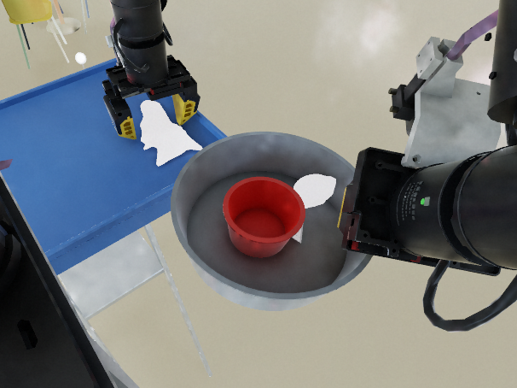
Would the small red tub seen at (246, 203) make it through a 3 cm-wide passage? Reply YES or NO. NO
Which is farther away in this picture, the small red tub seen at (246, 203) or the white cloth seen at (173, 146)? white cloth
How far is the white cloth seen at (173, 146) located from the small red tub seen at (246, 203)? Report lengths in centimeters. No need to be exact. 23
